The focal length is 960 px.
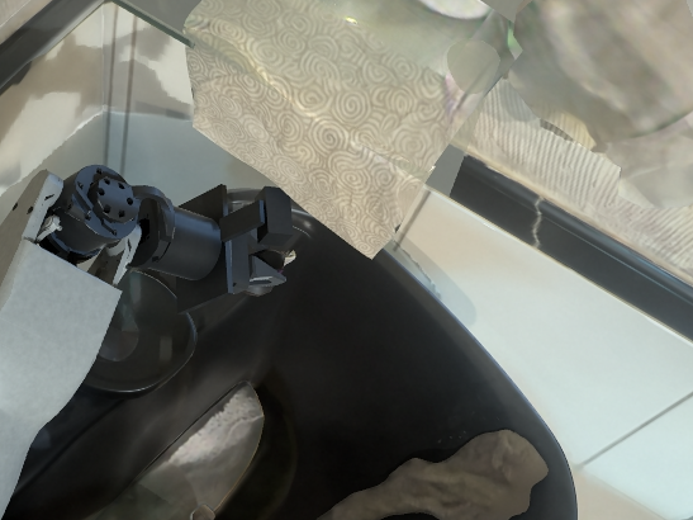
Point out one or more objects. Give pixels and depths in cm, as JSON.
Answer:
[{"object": "grey-brown cloth", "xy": [490, 461], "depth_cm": 100.7}, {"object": "patterned cloth", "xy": [394, 80], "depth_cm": 72.7}, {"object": "pale cloth", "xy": [626, 60], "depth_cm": 74.6}]

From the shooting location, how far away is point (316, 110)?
27.43 inches

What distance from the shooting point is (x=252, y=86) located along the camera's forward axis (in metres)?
0.714

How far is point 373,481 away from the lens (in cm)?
109.6

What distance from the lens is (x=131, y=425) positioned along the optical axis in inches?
40.57

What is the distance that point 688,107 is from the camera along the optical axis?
75.4 cm

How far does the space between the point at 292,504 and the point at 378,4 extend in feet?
2.022

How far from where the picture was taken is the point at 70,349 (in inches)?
28.10

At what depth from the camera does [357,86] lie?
2.342 feet

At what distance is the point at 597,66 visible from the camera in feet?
2.471

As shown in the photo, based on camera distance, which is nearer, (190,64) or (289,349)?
(190,64)

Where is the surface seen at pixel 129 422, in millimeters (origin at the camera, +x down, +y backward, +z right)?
(175, -1023, -232)

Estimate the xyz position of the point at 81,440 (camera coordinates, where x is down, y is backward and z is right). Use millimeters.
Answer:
(179, -946, -263)

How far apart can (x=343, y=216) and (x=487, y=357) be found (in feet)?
1.170

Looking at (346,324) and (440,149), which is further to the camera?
(346,324)

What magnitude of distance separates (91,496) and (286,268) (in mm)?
337

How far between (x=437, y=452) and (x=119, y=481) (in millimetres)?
375

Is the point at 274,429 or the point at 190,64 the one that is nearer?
the point at 190,64
